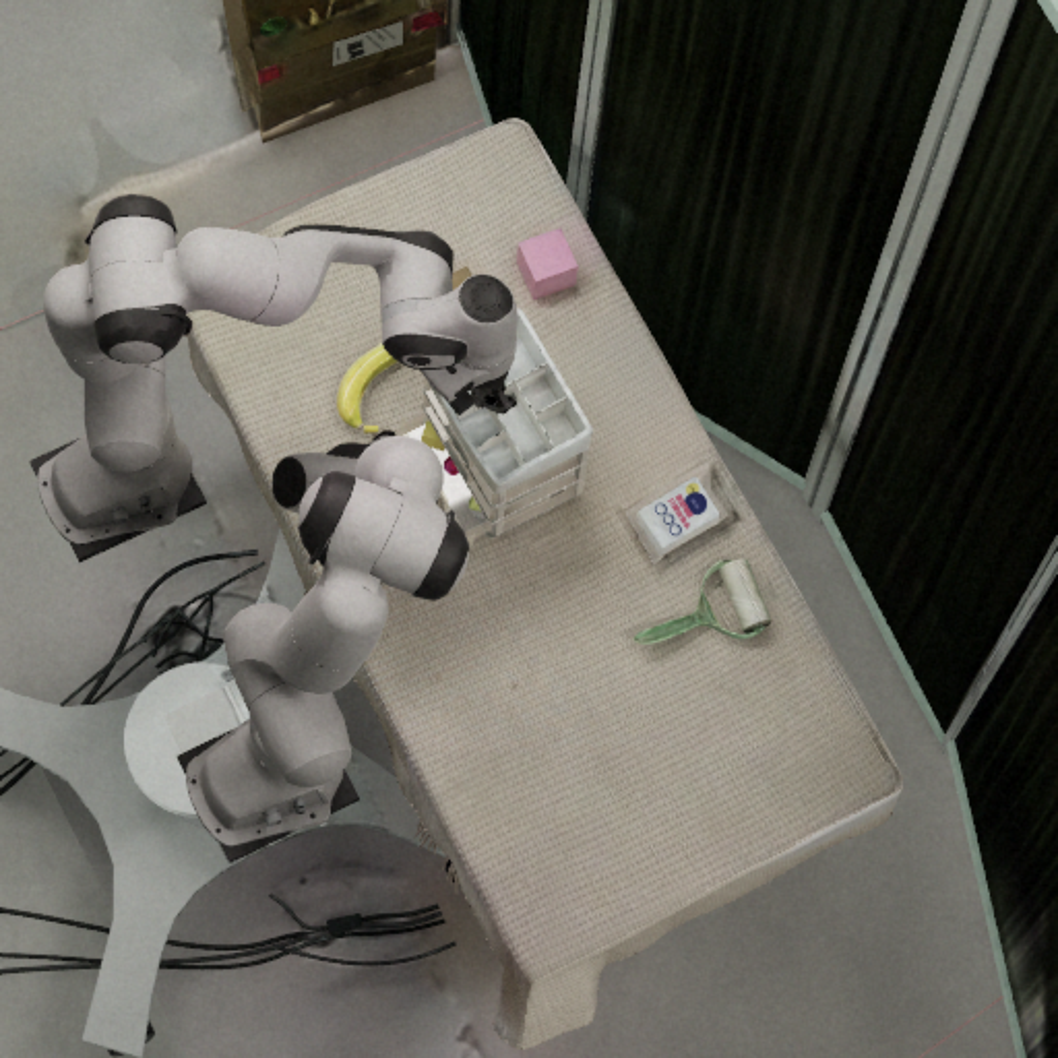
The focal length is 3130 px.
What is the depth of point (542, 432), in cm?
438.9
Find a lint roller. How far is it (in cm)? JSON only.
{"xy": [703, 614], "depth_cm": 453.3}
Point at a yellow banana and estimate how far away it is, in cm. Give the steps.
Location: (356, 383)
Edge pixels: (353, 427), (375, 347)
Size in the image = sqrt((375 - 353)^2 + (427 - 347)^2) = 83 px
Real size: about 12.5 cm
Distance from the camera = focal length * real size / size in the image = 3130 * 12.5 / 83 = 471.4 cm
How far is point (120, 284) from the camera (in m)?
3.897
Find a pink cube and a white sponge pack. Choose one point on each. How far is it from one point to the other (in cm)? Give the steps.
Pink cube: pixel (538, 257), depth: about 464.8 cm
White sponge pack: pixel (658, 523), depth: about 454.7 cm
Gap across the image: about 43.2 cm
Depth gap = 464.8 - 454.7 = 10.1 cm
Total distance = sqrt(gap across the image^2 + depth gap^2) = sqrt(43.2^2 + 10.1^2) = 44.4 cm
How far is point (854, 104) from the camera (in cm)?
419.9
